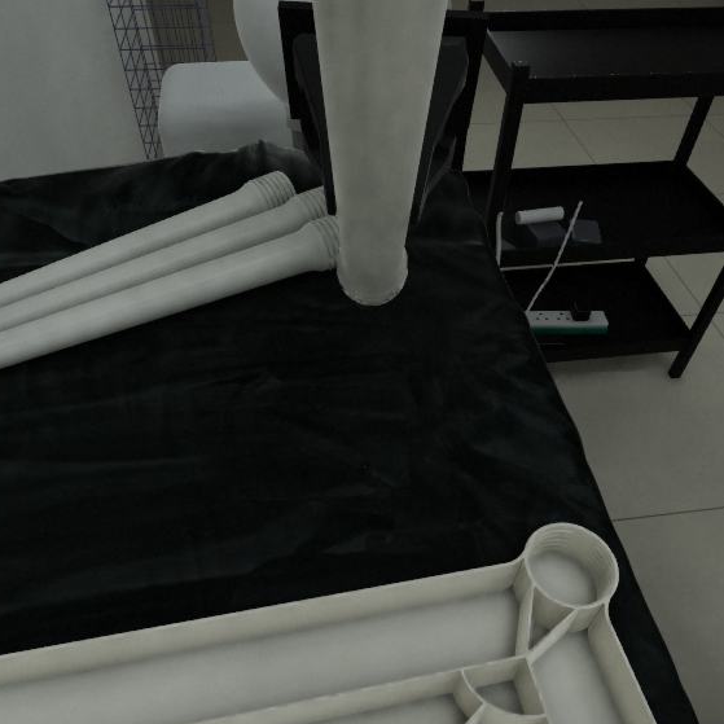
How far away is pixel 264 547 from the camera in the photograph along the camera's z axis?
451 millimetres

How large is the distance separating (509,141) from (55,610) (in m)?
0.957

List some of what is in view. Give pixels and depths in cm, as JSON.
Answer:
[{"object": "white table leg", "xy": [0, 349], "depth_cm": 55.3}]

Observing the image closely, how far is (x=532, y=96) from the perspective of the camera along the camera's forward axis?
103.1 cm

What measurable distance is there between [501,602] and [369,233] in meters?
0.272

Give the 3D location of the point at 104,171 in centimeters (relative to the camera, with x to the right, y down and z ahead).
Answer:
(-29.9, -22.1, 75.7)

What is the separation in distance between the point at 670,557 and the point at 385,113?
133.1 centimetres

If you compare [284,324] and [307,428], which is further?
[284,324]

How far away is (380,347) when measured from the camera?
23.28 inches

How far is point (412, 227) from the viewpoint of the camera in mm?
728

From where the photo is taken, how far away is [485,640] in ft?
1.322

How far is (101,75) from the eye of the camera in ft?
5.714

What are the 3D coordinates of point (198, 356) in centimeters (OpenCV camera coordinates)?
(-14.7, -0.4, 58.2)

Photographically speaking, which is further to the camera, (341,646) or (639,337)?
(639,337)

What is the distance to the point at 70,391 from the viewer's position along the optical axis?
21.64 inches

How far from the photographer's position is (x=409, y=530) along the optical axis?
0.460 metres

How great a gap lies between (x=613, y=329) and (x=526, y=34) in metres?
0.716

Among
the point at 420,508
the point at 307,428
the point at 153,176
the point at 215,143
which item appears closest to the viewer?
the point at 420,508
